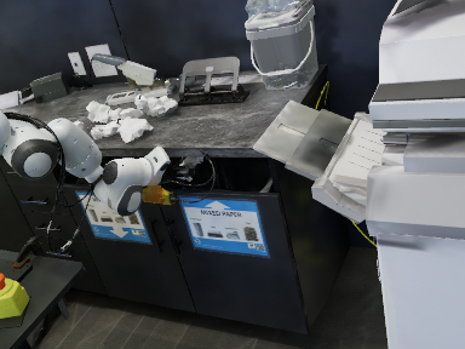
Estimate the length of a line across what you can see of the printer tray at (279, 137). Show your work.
True size ~ 9.8 cm
Edges: (272, 121), (301, 140)
Size in the image = sqrt((301 - 272)**2 + (140 - 121)**2) = 35 px
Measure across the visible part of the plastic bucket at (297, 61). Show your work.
True size ~ 22.8 cm
Edges: (280, 24), (294, 88)
Size in the image = sqrt((294 - 280)**2 + (88 - 24)**2) = 66 px
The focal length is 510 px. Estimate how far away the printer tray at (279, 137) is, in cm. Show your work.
Depth = focal length * true size / size in the image = 510 * 9.8 / 35 = 142.8 cm
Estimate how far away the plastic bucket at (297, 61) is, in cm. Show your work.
Depth = focal length * true size / size in the image = 510 * 22.8 / 66 = 176.2 cm
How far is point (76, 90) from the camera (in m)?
2.47
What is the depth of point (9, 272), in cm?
133.3
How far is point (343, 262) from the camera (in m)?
2.21
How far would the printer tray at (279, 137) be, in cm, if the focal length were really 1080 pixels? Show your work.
Depth = focal length * true size / size in the image = 1080 * 9.8 / 35 = 302.4 cm
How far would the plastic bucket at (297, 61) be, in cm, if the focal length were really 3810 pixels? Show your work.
Depth = focal length * true size / size in the image = 3810 * 22.8 / 66 = 1316.2 cm
